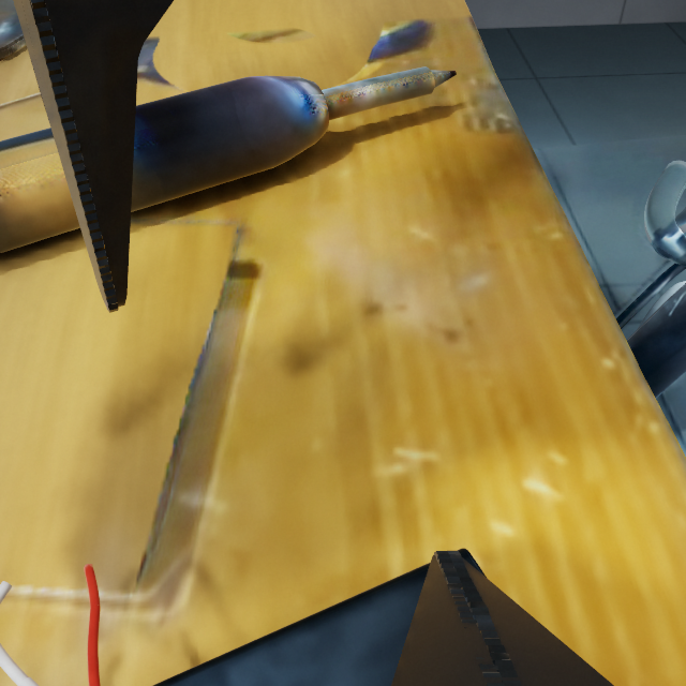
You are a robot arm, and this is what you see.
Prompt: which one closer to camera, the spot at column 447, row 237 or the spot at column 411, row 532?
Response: the spot at column 411, row 532

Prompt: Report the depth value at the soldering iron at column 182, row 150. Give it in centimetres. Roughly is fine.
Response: 17 cm

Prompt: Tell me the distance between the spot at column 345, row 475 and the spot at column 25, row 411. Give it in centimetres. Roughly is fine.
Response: 5 cm

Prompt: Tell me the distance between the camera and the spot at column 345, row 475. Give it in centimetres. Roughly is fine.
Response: 12 cm

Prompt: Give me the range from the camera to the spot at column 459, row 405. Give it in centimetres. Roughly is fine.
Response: 13 cm

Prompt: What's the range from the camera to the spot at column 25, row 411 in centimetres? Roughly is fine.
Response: 13 cm

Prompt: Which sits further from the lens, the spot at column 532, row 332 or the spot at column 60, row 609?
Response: the spot at column 532, row 332

